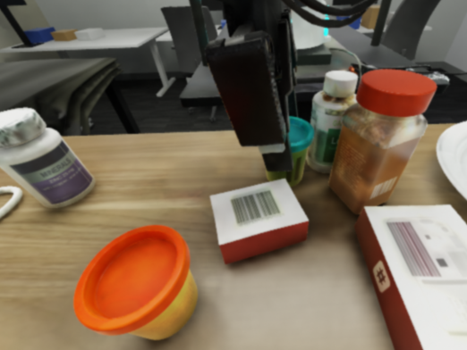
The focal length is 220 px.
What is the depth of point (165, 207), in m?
0.204
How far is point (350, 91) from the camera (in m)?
0.181
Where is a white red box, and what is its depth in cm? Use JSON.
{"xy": [464, 331], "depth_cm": 10.5}
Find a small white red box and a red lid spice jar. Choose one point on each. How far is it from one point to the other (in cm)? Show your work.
Small white red box: at (254, 230), depth ≈ 14.8 cm
Red lid spice jar: at (376, 160), depth ≈ 14.9 cm
Offset across the image ≈ 9.6 cm
Depth offset = 14.9 − 14.8 = 0.1 cm
Distance = √(offset across the image² + depth offset²) = √(9.6² + 0.1²) = 9.6 cm
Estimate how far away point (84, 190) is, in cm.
21.4
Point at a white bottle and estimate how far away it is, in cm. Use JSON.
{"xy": [35, 164], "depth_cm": 17.7}
